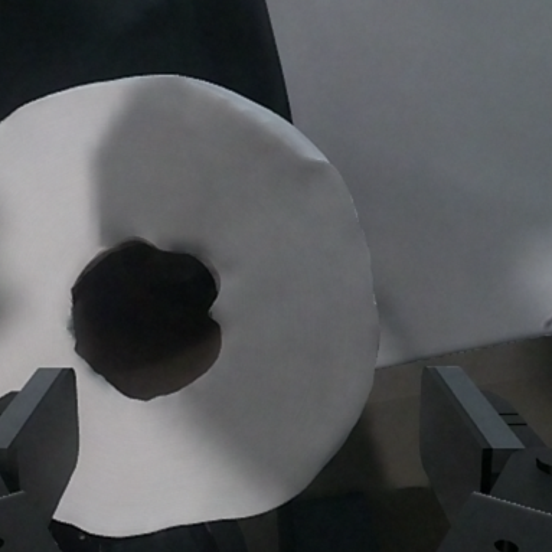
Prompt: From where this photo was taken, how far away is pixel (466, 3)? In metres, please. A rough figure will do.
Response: 0.27

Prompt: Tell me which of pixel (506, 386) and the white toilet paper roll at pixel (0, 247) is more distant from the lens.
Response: pixel (506, 386)

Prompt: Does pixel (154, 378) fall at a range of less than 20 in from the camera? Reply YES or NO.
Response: YES

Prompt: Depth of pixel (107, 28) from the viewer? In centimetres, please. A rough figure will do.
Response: 27

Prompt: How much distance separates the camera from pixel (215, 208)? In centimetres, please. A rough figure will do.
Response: 19

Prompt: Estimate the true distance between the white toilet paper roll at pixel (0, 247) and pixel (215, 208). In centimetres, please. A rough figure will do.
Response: 6

